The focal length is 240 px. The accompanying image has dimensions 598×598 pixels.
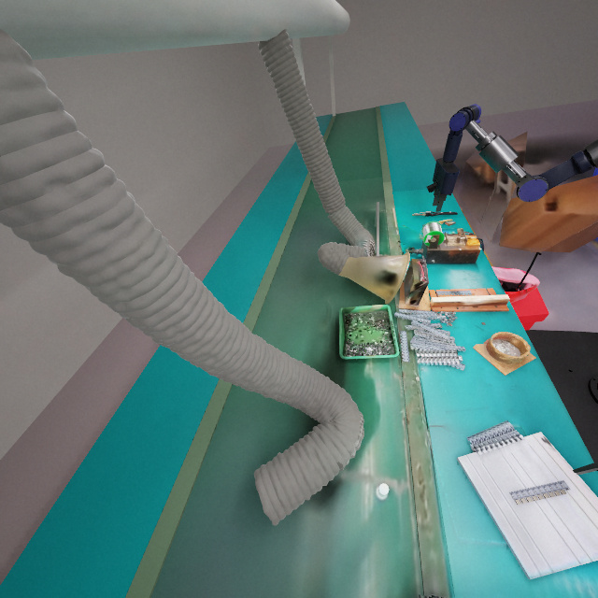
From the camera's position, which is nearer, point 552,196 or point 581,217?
point 581,217

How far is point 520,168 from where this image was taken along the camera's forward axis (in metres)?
0.805

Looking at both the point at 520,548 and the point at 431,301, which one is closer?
the point at 520,548

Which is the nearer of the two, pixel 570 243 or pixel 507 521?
pixel 507 521

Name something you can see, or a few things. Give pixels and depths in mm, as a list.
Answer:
- white rectangular board [552, 540]: 422 mm
- component strip [538, 492]: 464 mm

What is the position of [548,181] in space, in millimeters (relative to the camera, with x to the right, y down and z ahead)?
(855, -401, 818)

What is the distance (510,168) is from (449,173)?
178 millimetres

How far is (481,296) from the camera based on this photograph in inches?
30.29

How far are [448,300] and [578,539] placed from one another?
552 mm

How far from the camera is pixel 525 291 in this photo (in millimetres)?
1018

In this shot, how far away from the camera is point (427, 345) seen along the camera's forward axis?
711 millimetres

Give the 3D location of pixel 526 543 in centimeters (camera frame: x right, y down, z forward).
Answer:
(40.4, 43.4, 42.5)

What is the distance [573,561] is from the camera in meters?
0.404

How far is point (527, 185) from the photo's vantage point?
81.4cm

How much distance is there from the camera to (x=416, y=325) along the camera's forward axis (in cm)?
76.0

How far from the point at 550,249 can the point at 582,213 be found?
1.362 feet

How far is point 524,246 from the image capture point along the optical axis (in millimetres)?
1608

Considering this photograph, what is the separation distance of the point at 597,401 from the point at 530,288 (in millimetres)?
446
